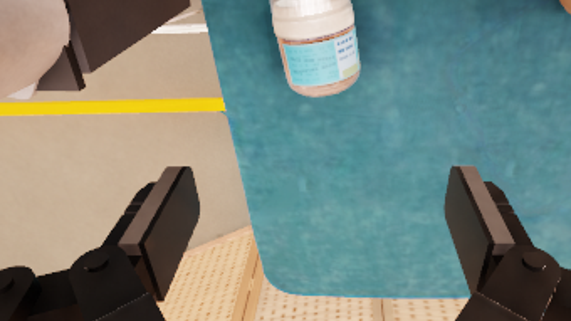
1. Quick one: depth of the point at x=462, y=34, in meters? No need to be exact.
0.37 meters
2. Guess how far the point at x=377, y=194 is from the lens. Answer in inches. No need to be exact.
19 inches
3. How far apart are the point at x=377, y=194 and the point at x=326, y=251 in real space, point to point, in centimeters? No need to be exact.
12 centimeters
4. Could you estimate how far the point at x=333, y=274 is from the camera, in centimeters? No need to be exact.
58 centimeters
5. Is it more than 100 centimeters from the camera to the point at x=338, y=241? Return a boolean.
false
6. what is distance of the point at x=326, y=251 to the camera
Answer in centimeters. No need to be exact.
55 centimeters
